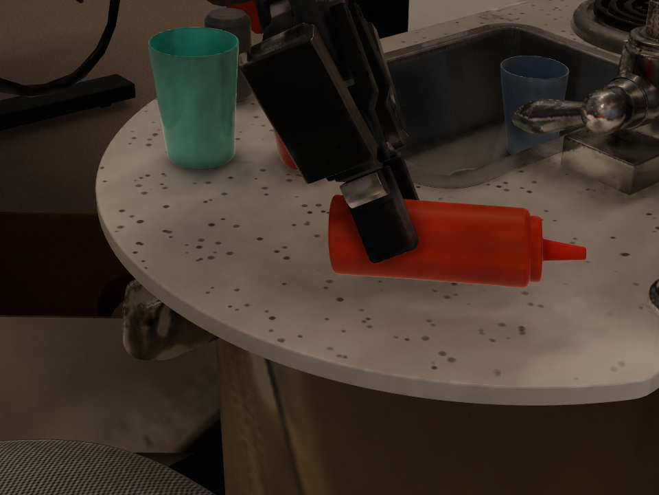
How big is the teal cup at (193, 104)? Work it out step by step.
Real span ≈ 7.9 cm
Opposite edges: (193, 26), (193, 168)
Apparent span = 168 - 26 = 142 px
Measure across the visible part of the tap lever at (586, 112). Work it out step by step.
Real span ≈ 7.2 cm
Opposite edges: (522, 129), (644, 98)
Apparent span = sqrt((644 - 522)^2 + (129 - 98)^2) = 126 px
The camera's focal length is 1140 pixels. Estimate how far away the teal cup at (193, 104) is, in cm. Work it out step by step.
Depth = focal length * real span / apparent span = 1140 * 7.9 / 142 = 63.4 cm
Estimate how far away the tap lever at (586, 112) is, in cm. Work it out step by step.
Depth = focal length * real span / apparent span = 1140 * 7.2 / 126 = 65.1 cm
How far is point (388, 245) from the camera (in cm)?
47.7
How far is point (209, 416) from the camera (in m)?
1.176
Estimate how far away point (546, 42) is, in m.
0.840
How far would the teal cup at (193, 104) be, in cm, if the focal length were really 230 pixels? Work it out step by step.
Depth = focal length * real span / apparent span = 230 * 7.9 / 142 = 12.8 cm
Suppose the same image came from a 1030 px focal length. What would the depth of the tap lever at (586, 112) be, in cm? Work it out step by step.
Depth = focal length * real span / apparent span = 1030 * 7.2 / 126 = 58.9 cm
